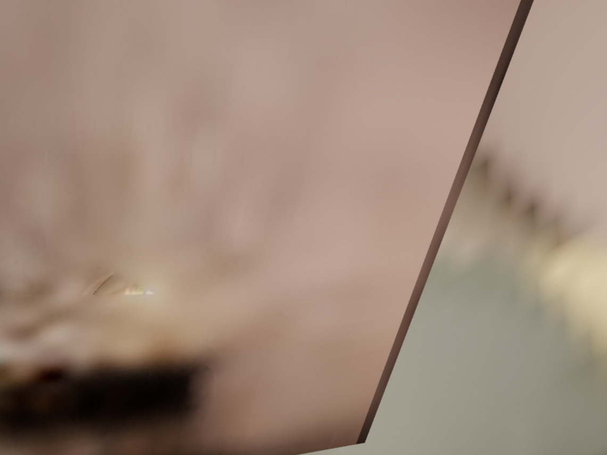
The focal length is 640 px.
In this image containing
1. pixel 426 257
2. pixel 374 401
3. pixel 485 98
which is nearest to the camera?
pixel 485 98

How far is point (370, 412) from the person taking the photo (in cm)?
304.1

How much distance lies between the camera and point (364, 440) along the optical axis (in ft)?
10.37

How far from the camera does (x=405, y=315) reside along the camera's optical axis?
272.5 centimetres

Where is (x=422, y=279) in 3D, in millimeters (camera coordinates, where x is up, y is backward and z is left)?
(-215, -2633, -491)

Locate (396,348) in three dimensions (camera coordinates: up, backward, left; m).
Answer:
(-0.534, -2.830, -0.412)

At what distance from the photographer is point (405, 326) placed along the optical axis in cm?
276.4

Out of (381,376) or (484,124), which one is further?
(381,376)

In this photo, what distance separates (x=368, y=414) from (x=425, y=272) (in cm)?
84.5

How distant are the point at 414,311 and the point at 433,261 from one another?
266 mm

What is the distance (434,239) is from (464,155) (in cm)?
37.4

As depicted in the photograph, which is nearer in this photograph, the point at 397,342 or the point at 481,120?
the point at 481,120

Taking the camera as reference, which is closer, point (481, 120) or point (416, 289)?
point (481, 120)

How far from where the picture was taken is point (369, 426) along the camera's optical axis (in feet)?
10.19

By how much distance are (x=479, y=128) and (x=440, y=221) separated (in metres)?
0.40

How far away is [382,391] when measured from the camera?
2981mm

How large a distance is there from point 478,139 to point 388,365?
1131 millimetres

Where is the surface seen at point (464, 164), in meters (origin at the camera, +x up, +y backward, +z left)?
(0.234, -2.351, -0.594)

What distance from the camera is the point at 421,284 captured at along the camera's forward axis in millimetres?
2645

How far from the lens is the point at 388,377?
2.93 metres

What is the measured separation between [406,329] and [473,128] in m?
0.96

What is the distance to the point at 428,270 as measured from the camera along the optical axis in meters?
2.61

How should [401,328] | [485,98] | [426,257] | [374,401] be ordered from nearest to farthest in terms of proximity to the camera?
[485,98] < [426,257] < [401,328] < [374,401]
